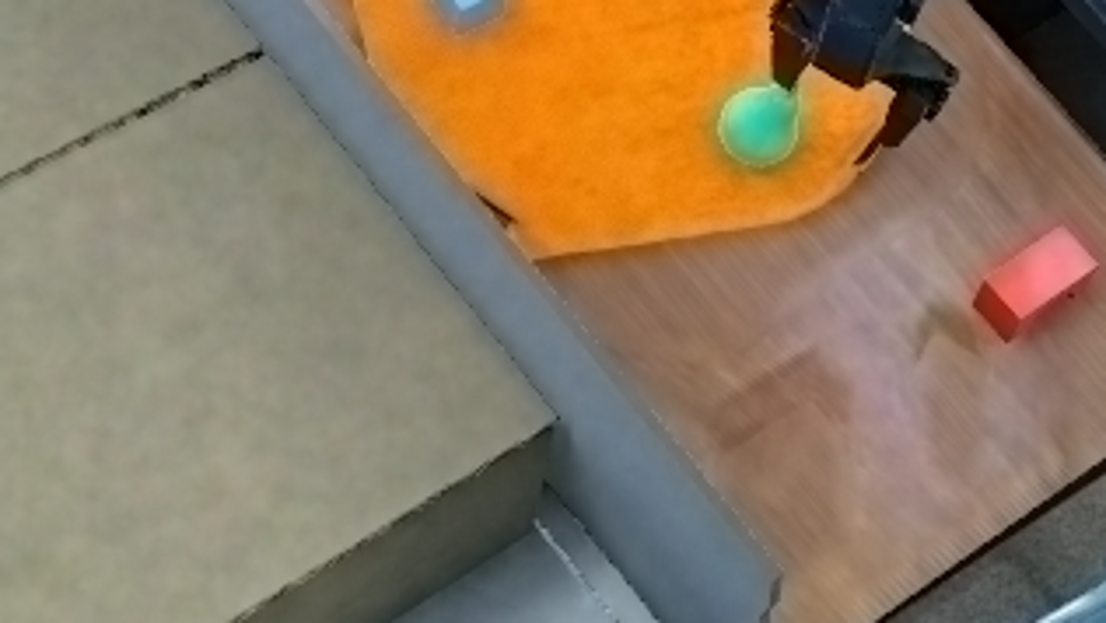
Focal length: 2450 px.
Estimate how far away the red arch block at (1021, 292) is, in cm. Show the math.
Real size ≈ 6.5 cm
Opposite edges: (983, 320), (1084, 249)
Apparent size = √((1084 − 983)² + (320 − 249)²) = 123 px
Distance from the camera = focal length × real size ÷ apparent size = 2450 × 6.5 ÷ 123 = 129.5 cm
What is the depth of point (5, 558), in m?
1.08
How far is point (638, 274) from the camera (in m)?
1.25
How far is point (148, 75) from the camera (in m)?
1.22
